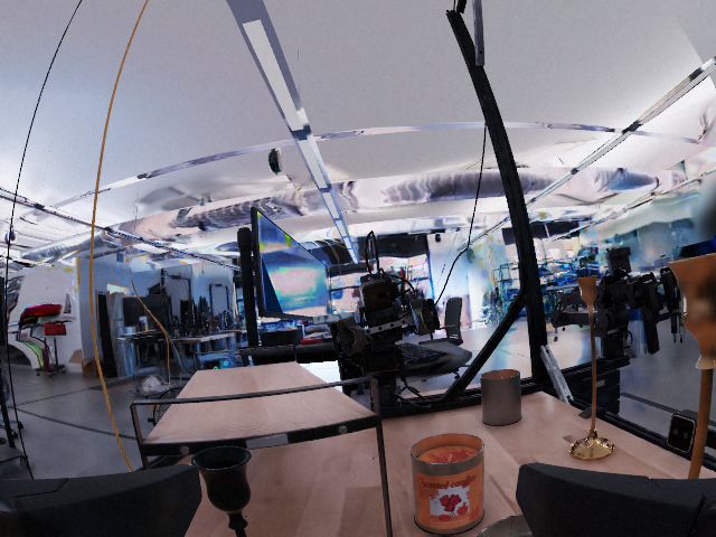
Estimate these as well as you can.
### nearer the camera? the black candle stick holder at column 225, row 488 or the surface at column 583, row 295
The black candle stick holder at column 225, row 488

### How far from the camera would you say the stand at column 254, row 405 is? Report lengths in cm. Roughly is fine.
32 cm

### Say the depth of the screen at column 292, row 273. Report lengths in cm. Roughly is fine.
138 cm

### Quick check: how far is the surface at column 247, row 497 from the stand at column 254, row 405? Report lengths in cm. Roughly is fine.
19 cm

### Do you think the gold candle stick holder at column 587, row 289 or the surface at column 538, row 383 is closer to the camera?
The gold candle stick holder at column 587, row 289

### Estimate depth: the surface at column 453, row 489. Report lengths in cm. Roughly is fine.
26 cm

